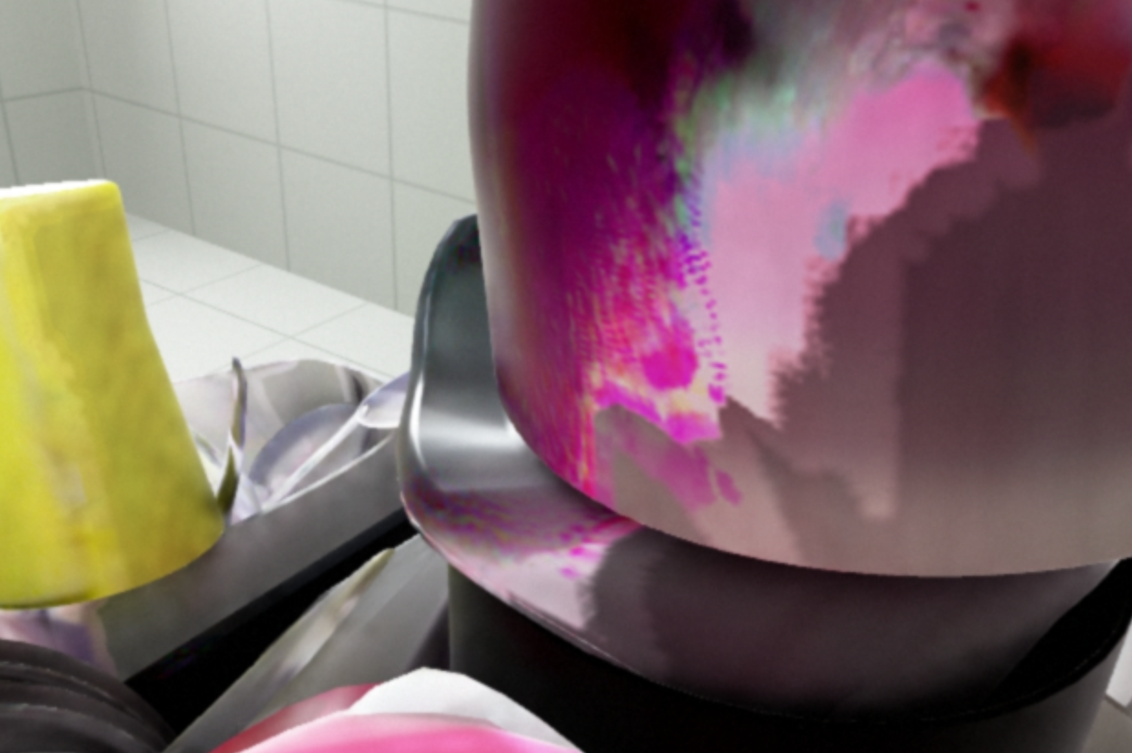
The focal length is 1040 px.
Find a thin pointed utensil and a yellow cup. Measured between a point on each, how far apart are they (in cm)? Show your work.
Thin pointed utensil: pixel (238, 393), depth ≈ 31.1 cm
Yellow cup: pixel (46, 348), depth ≈ 31.6 cm
Gap in the image plane ≈ 6.2 cm
Depth gap = 31.6 - 31.1 = 0.5 cm
Straight-line distance = √(gap in the image plane² + depth gap²) = √(6.2² + 0.5²) = 6.2 cm
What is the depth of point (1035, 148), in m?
0.133
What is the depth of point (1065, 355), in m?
0.144
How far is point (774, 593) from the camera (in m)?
0.179
